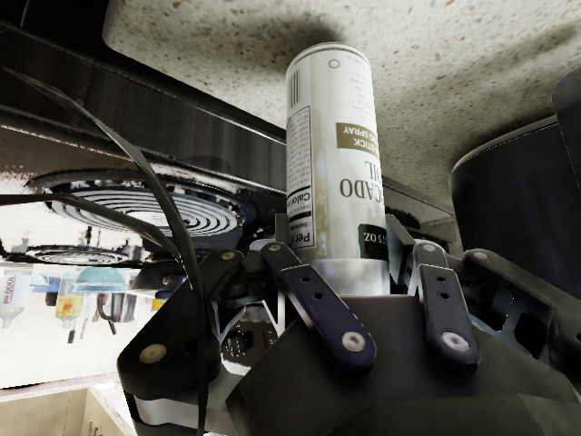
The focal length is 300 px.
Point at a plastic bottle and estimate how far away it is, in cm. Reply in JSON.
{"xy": [12, 294], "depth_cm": 129.6}
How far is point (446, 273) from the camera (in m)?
0.10
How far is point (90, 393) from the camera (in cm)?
153.7
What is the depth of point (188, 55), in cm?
19.4
